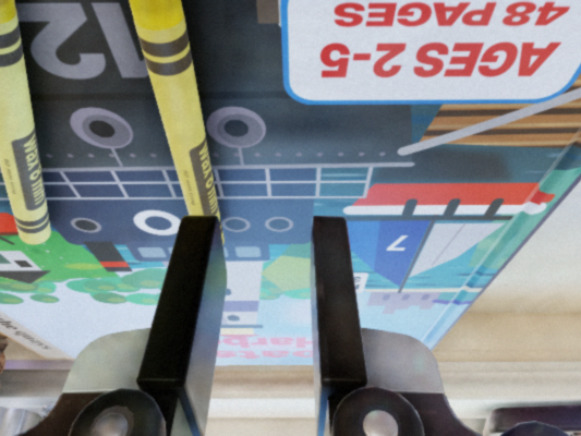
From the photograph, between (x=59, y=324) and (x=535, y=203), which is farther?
(x=59, y=324)

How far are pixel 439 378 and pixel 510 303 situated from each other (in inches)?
13.05

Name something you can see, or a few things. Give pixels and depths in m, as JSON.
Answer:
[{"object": "yellow crayon", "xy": [160, 24], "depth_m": 0.071}]

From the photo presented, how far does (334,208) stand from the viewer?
12.9 centimetres

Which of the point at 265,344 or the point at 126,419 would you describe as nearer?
the point at 126,419

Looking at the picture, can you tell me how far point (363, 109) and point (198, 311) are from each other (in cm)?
5.4

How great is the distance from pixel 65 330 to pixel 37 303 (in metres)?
0.04

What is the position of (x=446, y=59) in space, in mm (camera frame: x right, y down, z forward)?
(30, -30, 86)

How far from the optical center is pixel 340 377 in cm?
6.6

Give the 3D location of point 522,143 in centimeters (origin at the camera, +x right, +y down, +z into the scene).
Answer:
(5.5, -1.8, 10.6)

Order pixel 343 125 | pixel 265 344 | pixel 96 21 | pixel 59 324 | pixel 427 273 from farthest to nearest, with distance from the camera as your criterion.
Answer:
1. pixel 265 344
2. pixel 59 324
3. pixel 427 273
4. pixel 343 125
5. pixel 96 21

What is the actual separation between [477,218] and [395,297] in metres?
0.06

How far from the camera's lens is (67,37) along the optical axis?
0.08 metres

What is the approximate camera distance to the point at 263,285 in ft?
0.57

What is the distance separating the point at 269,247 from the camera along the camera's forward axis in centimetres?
14.9

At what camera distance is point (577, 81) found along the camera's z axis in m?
0.09

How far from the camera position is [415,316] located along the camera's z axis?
203 millimetres

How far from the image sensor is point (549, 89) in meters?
0.09
